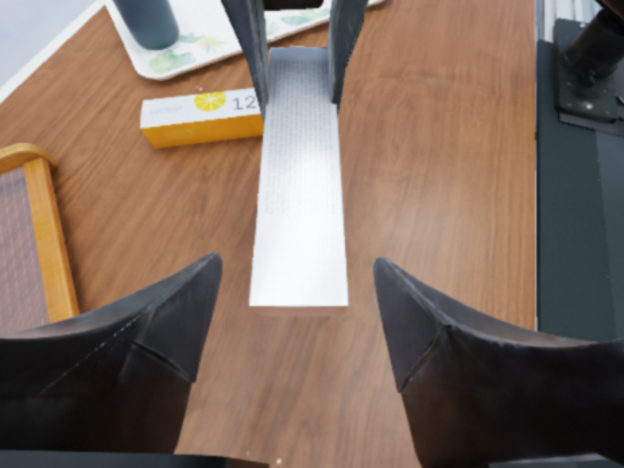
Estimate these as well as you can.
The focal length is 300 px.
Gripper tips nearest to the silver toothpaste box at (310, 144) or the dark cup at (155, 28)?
the silver toothpaste box
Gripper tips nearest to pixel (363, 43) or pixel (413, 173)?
pixel (413, 173)
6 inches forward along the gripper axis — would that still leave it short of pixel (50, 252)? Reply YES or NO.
NO
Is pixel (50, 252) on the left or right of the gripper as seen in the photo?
left
